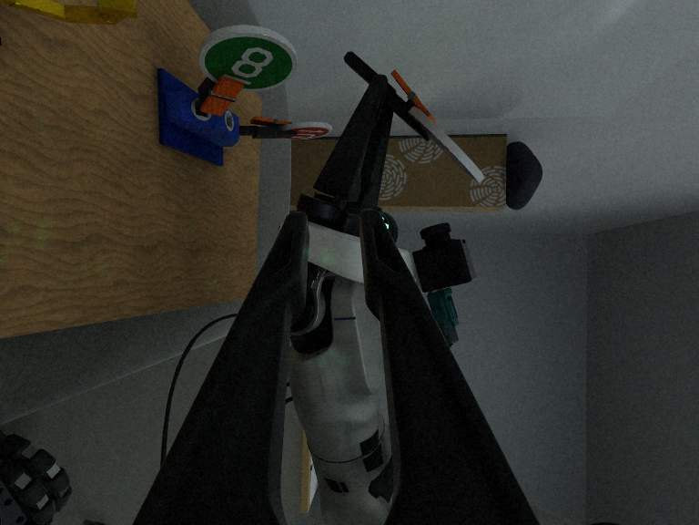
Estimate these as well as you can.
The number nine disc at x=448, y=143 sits 19 cm from the camera.
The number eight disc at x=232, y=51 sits 22 cm from the camera.
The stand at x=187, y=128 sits 30 cm from the camera.
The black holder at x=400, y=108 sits 22 cm from the camera.
